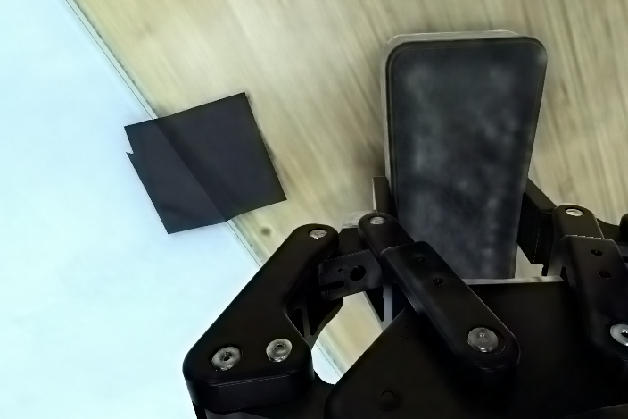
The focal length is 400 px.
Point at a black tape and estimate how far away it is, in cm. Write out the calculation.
Location: (191, 162)
Opposite edges: (143, 185), (263, 142)
Apparent span = sqrt((263 - 143)^2 + (185 - 142)^2) = 127 px
Actual span ≈ 5.2 cm
Distance from the camera = focal length * actual span / apparent span = 400 * 5.2 / 127 = 16.4 cm
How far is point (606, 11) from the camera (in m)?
0.148
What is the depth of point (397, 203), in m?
0.146
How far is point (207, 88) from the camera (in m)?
0.155
